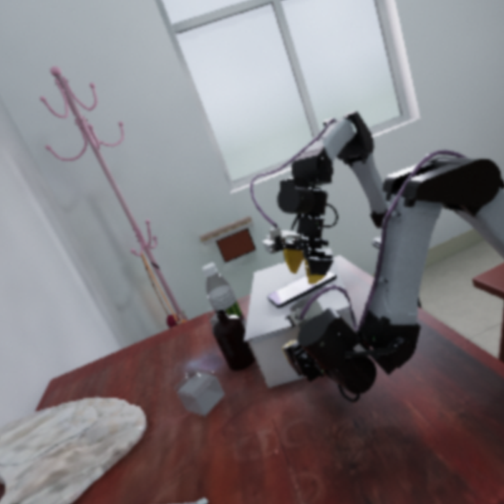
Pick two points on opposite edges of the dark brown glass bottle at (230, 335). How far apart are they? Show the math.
Actual span ≈ 14.9 cm
Opposite edges: (219, 310), (245, 367)
Span in the image = √((245 − 219)² + (367 − 310)²) = 63 px
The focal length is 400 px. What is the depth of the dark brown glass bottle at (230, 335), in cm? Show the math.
Depth = focal length × actual span ÷ span in the image = 400 × 14.9 ÷ 63 = 94.6 cm
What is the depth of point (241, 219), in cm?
228.2
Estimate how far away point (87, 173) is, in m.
2.041
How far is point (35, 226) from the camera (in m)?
1.641
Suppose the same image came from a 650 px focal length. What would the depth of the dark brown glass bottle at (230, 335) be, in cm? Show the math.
Depth = focal length × actual span ÷ span in the image = 650 × 14.9 ÷ 63 = 153.7 cm
